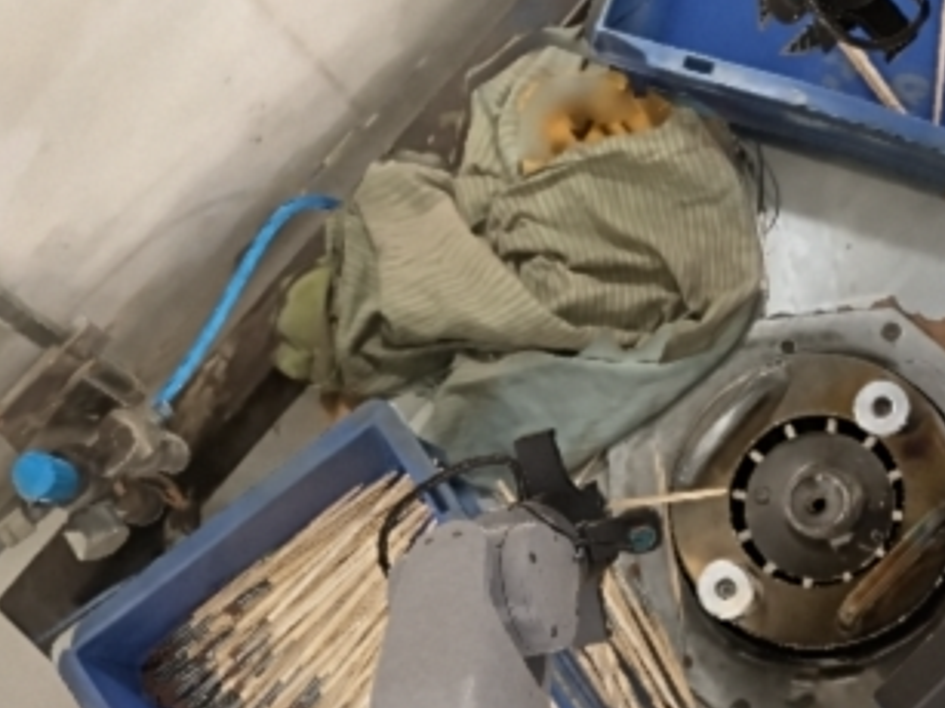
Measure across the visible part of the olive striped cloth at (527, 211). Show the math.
Physical size ≈ 31.1 cm
Endpoints: (345, 231), (744, 189)
Size in the image = √((744 − 345)² + (231 − 189)²) = 401 px
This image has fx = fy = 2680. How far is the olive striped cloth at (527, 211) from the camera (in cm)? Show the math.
Distance from the camera = focal length × physical size / size in the image = 2680 × 31.1 / 401 = 207.9 cm
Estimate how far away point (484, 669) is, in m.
1.474
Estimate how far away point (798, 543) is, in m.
2.006
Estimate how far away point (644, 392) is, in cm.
203.2
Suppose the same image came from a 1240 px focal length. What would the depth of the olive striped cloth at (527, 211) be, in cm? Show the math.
Distance from the camera = focal length × physical size / size in the image = 1240 × 31.1 / 401 = 96.2 cm
